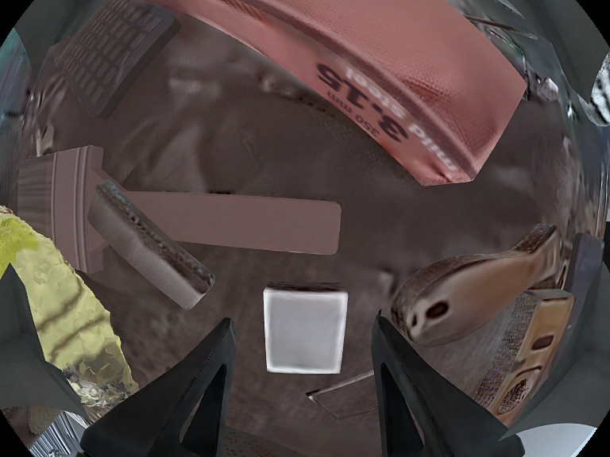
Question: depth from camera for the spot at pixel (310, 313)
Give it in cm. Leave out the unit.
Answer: 9.7

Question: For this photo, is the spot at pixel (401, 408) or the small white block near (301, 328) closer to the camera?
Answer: spot at pixel (401, 408)

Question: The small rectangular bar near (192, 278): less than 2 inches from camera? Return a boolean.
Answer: False

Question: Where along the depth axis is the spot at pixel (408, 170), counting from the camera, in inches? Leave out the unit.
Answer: 3.9

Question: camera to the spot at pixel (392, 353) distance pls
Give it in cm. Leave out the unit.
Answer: 7.1

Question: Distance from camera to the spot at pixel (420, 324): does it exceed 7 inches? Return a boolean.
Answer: False

